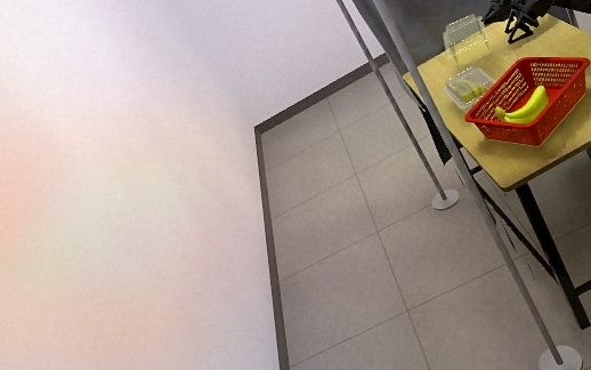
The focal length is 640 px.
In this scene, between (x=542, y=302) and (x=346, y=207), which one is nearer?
(x=542, y=302)

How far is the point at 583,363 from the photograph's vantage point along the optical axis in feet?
7.19

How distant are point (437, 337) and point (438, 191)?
82.7 cm

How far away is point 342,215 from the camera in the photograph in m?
3.55

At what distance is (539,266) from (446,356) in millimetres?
526

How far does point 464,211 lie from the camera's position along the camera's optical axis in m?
3.07

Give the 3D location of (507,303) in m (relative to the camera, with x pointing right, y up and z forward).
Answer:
(0.828, -0.462, 2.539)

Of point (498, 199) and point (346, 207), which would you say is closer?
point (498, 199)

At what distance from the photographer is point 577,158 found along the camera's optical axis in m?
2.95

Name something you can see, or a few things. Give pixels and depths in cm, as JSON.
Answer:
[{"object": "red plastic basket", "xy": [541, 131], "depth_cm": 193.6}, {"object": "clear plastic clamshell container", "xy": [472, 38], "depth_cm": 233.6}]

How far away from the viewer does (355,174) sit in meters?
3.81

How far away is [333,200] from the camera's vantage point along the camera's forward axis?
12.181ft

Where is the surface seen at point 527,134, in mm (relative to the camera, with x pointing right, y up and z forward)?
(695, 152, 1933)

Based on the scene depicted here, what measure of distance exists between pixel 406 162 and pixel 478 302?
1.18m

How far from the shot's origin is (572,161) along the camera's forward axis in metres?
2.96

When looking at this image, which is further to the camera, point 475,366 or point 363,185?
point 363,185

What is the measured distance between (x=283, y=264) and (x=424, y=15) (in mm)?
1533

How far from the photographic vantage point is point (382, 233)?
325.5 centimetres
